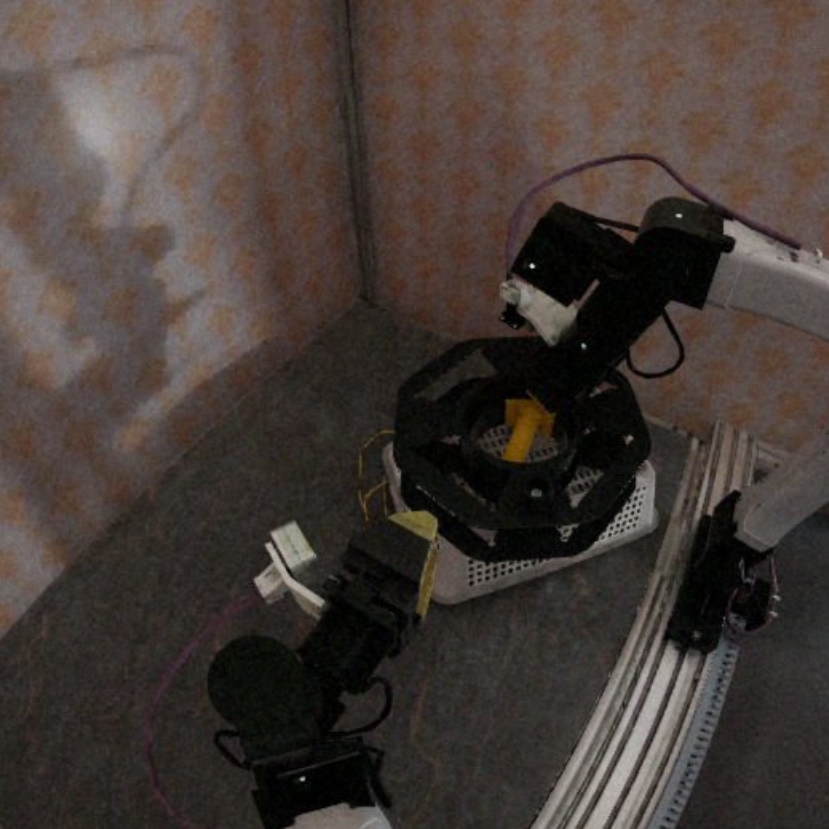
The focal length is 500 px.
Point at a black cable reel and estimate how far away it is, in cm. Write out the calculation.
Position in the image: (472, 412)
Edges: (393, 454), (651, 443)
Span in the image = √((651 − 393)² + (454 − 443)²) = 258 px
Actual span ≈ 25.6 cm
Distance = focal length × actual span ÷ span in the image = 500 × 25.6 ÷ 258 = 49.6 cm
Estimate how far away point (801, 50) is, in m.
0.384
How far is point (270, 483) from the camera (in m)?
0.709
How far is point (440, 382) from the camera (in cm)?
85.5
